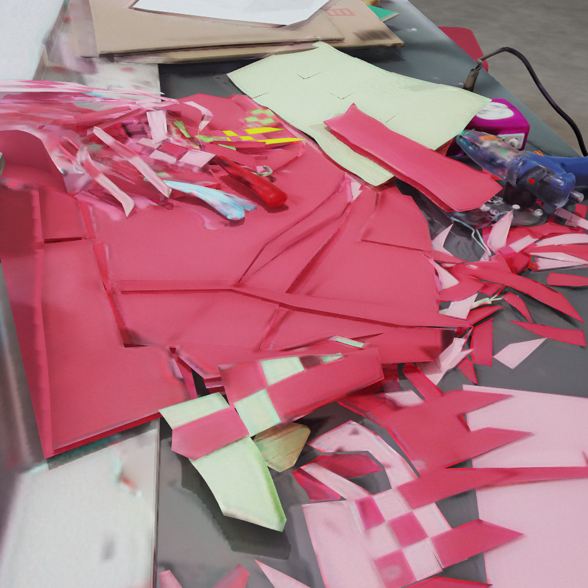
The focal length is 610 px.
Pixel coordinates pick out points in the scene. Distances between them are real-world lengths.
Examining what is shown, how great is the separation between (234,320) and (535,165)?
0.28 meters

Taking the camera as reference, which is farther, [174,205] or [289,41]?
[289,41]

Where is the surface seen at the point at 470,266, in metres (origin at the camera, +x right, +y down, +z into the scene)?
(0.127, -0.019, 0.449)

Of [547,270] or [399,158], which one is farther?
[399,158]

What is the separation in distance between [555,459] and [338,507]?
121mm

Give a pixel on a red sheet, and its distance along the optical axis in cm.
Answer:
(130, 392), 32.7 cm

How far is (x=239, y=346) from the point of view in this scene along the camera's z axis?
361mm

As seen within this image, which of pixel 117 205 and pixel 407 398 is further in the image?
pixel 117 205

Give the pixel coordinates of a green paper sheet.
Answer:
(446, 107)

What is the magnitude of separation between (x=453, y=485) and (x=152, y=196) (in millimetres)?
316

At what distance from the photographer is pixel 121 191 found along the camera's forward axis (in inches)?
18.64

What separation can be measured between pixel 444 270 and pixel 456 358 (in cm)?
8.6

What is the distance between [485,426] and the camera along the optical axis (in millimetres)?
342

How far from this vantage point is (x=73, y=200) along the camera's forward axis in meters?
0.48

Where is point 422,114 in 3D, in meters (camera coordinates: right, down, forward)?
(0.116, -0.163, 0.572)

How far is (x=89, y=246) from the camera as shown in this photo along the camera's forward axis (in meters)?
0.43

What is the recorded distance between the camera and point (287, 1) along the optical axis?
0.85 meters

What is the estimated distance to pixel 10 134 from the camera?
0.51 m

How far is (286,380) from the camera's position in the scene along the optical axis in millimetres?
330
